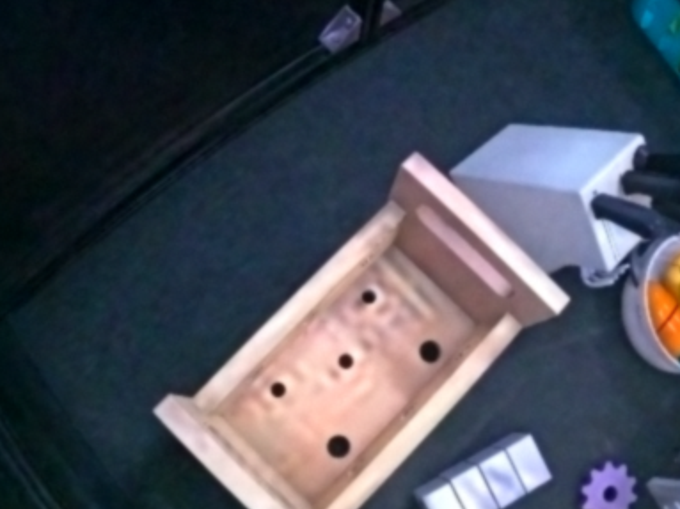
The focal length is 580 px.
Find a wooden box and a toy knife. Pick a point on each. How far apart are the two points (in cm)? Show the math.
Wooden box: at (409, 258), depth ~ 43.6 cm
Toy knife: at (625, 211), depth ~ 30.2 cm
Offset across the image ~ 11.3 cm
Depth offset = 43.6 - 30.2 = 13.4 cm
Total distance = sqrt(offset across the image**2 + depth offset**2) = sqrt(11.3**2 + 13.4**2) = 17.5 cm
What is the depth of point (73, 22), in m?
0.251
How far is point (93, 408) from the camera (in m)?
0.406
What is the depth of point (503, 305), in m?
0.367
